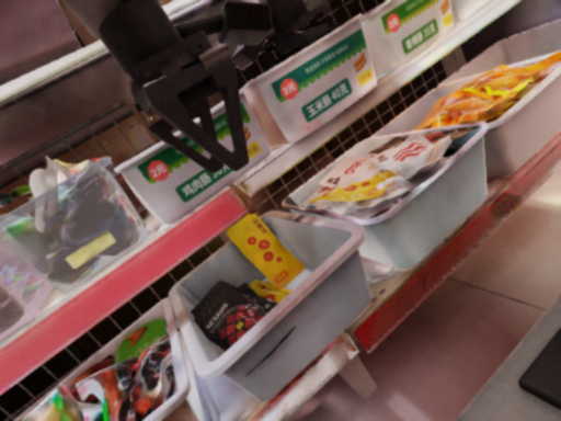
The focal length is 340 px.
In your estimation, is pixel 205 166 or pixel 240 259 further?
pixel 240 259

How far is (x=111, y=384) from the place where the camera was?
42.5 centimetres

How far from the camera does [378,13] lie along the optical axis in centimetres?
51.5

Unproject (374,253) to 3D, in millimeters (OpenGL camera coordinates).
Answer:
(149, -69, -544)

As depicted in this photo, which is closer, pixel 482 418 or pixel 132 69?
pixel 132 69

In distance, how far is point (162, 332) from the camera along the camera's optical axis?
56.8 cm

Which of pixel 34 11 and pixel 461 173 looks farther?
pixel 461 173

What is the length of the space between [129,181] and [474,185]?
50.1 cm

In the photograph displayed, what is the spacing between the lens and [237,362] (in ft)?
1.310

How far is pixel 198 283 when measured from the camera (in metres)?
0.687

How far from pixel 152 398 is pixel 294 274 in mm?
340

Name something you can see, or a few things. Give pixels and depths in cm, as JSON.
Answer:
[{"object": "clear container", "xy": [96, 209], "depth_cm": 41.5}, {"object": "white packet", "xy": [423, 151], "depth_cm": 52.6}, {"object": "orange packet", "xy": [449, 112], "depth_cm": 62.2}, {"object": "glossy snack packet", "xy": [147, 360], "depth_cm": 44.7}, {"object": "grey bin", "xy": [321, 313], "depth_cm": 44.4}]

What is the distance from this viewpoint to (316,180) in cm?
75.0

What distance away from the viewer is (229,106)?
259mm

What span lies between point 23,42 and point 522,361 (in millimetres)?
606

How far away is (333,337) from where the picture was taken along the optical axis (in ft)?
1.515

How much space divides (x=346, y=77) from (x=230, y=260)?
41.8 centimetres

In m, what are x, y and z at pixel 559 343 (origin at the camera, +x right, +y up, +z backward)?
(0.242, -0.116, -0.297)
